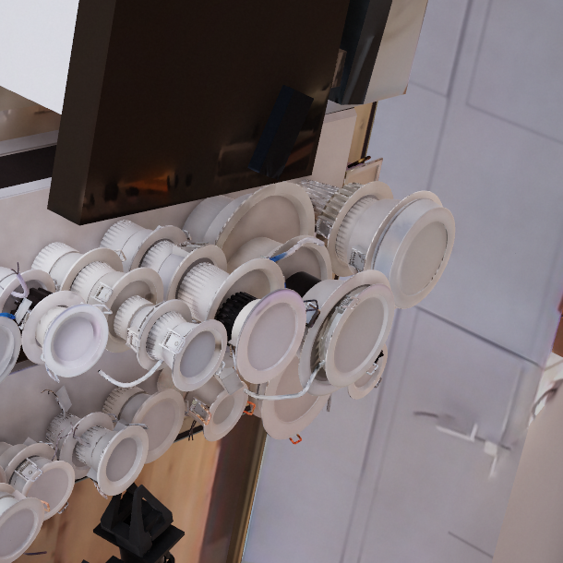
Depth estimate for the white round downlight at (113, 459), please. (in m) 2.01 metres
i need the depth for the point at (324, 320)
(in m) 1.99 metres
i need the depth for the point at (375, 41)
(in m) 1.86 metres
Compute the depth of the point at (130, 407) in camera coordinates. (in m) 2.11 metres
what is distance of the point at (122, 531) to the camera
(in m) 2.09 metres
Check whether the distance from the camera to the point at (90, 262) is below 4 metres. yes
